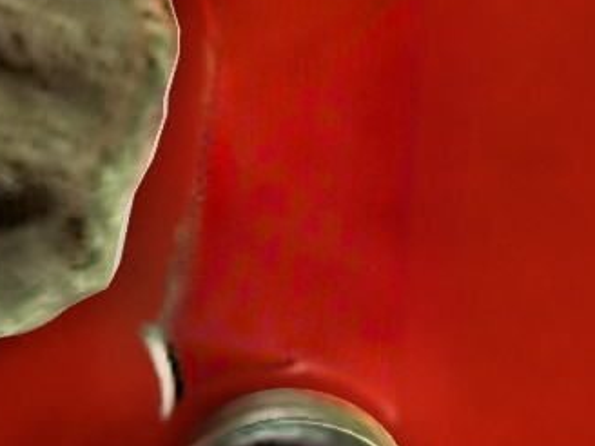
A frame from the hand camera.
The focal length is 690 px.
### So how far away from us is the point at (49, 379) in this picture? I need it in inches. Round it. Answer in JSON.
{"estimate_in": 6}

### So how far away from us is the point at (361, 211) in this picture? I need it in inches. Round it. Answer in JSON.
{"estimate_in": 6}

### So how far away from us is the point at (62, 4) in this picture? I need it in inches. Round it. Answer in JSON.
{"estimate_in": 4}

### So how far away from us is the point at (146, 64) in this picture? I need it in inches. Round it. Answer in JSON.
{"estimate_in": 5}

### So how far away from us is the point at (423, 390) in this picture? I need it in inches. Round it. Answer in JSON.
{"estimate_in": 6}

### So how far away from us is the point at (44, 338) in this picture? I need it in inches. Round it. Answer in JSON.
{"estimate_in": 6}

